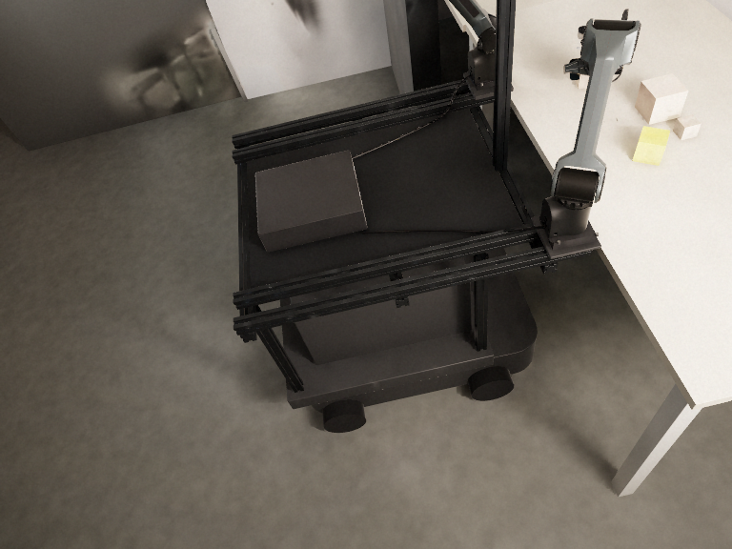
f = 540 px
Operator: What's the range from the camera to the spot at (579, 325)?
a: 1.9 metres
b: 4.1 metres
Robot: a: 1.9 metres
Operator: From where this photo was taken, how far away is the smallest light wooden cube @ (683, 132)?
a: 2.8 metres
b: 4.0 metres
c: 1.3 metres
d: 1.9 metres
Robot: c: 1.3 metres
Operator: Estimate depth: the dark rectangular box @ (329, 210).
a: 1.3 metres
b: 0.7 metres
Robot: a: 1.3 metres
